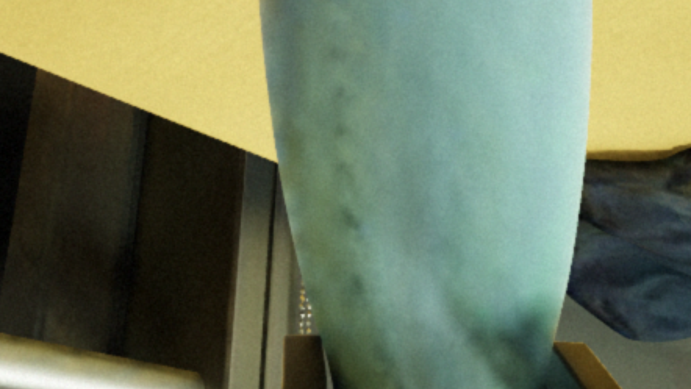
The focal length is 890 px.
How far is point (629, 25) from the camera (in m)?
0.459
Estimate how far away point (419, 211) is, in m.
0.143
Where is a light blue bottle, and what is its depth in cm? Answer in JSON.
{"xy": [476, 80], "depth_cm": 14.4}
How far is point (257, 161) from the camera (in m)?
0.702
